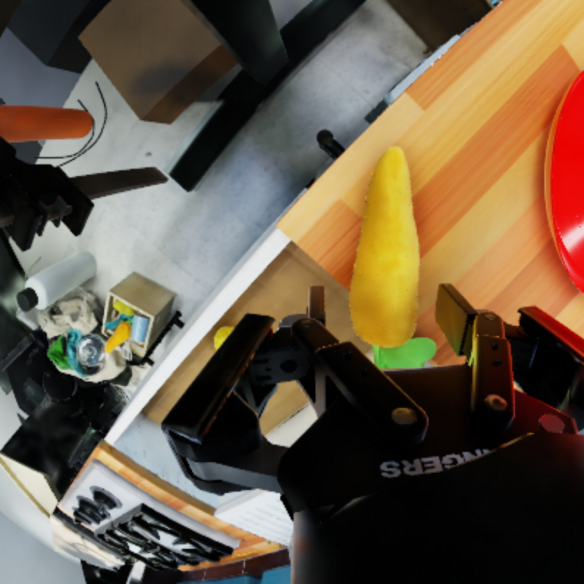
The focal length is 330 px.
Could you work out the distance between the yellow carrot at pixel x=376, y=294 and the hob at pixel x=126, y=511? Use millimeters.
441
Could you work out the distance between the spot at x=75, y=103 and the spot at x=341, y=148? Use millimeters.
817
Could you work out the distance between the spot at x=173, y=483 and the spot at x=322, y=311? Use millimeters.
340
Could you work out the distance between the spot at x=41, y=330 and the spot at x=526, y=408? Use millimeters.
1212
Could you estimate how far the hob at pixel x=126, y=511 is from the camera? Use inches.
13.3
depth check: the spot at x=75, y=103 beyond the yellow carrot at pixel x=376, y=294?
yes
